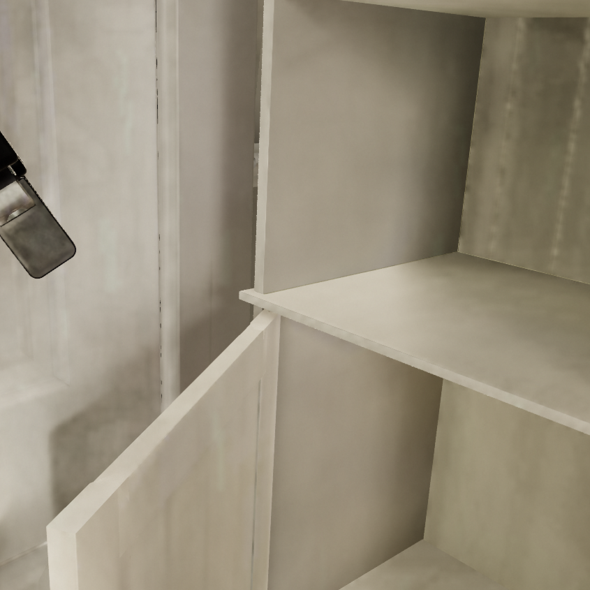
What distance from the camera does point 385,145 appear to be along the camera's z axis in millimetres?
715

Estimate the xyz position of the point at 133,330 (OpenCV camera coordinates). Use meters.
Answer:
(-0.167, 0.037, 0.787)

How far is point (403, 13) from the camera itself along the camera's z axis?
689mm

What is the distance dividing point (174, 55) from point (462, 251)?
0.364m

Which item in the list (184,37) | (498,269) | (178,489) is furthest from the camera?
(498,269)

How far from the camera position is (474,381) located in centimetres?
49.6

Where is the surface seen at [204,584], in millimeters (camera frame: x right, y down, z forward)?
(-65, 206, 537)

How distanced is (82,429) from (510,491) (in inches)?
18.42

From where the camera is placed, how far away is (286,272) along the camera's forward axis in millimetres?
666

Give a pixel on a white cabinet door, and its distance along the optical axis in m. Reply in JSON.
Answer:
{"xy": [182, 486], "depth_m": 0.469}

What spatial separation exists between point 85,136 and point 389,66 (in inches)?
11.11

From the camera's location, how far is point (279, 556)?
0.759 metres

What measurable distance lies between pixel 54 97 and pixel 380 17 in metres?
0.291

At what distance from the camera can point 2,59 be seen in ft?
2.057

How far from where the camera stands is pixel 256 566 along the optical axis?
67.8 centimetres

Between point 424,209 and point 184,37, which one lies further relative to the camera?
point 424,209

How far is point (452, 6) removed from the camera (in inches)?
25.50

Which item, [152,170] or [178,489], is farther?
[152,170]
